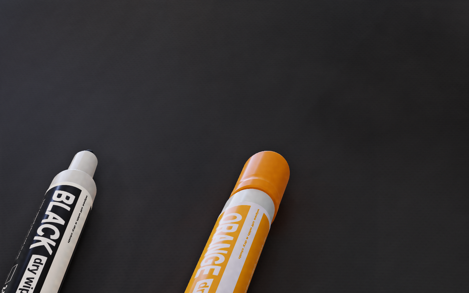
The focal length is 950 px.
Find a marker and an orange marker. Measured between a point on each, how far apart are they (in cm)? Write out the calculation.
Marker: at (47, 242), depth ≈ 31.9 cm
Orange marker: at (246, 239), depth ≈ 31.1 cm
Gap across the image ≈ 6.7 cm
Depth gap = 31.9 − 31.1 = 0.8 cm
Straight-line distance = √(gap across the image² + depth gap²) = √(6.7² + 0.8²) = 6.7 cm
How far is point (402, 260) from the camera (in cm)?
32.5
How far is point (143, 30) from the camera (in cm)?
46.8
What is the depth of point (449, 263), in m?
0.322
